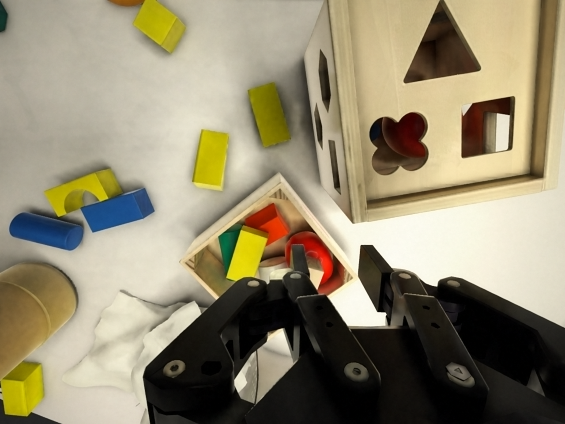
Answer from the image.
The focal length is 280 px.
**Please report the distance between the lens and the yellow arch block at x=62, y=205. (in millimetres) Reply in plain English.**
The distance from the camera to the yellow arch block at x=62, y=205 comes out to 301 millimetres.

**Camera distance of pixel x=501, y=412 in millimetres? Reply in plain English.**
The camera is separated from pixel x=501, y=412 by 67 millimetres.

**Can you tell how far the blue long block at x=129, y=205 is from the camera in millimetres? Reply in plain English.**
The image puts the blue long block at x=129, y=205 at a depth of 303 millimetres.

